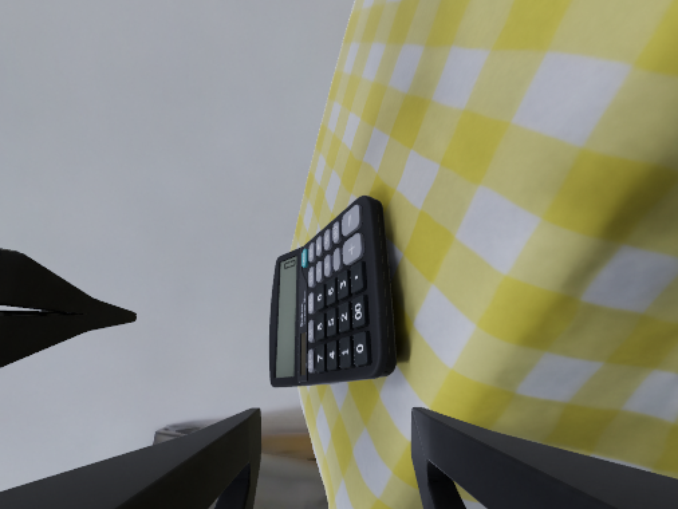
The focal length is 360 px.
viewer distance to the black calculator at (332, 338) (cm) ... 24.4
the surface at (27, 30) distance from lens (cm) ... 53.2
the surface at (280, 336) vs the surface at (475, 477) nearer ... surface at (475, 477)
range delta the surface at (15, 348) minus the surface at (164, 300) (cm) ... -71.5
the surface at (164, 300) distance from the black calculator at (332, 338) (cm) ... 73.5
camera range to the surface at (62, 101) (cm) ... 59.1
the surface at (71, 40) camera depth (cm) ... 55.3
